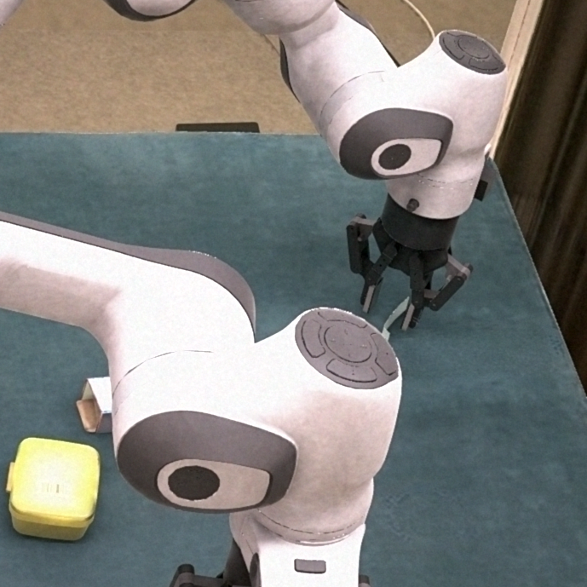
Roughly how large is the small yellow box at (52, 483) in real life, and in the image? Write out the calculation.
Physical span ≈ 9.4 cm
Endpoints: (45, 537), (59, 441)
Apparent span = sqrt((59 - 45)^2 + (537 - 441)^2) = 97 px
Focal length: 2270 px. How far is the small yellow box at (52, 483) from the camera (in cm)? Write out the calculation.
Depth = focal length * physical span / apparent span = 2270 * 9.4 / 97 = 220.0 cm
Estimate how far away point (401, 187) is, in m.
2.210
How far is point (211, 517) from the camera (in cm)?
214.1
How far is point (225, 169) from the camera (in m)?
2.517
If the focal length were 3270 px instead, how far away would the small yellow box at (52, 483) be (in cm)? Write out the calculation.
Depth = focal length * physical span / apparent span = 3270 * 9.4 / 97 = 316.9 cm
